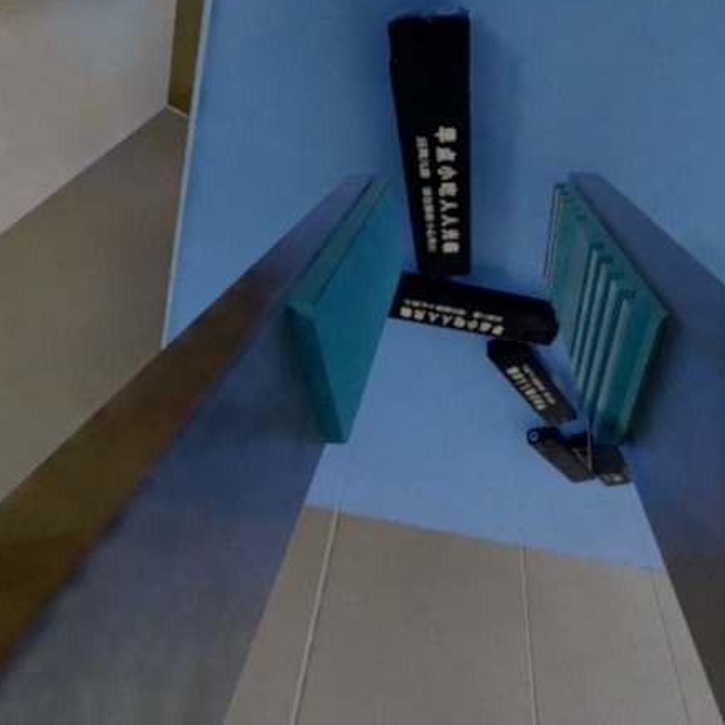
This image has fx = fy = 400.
3D dist the black lighter @ column 439, row 110 to the spot at column 184, row 318: 159 millimetres
3D dist the spot at column 206, row 53 to the spot at column 45, row 383: 719 millimetres
Euclidean the spot at column 212, row 88–the spot at column 346, row 712: 759 millimetres
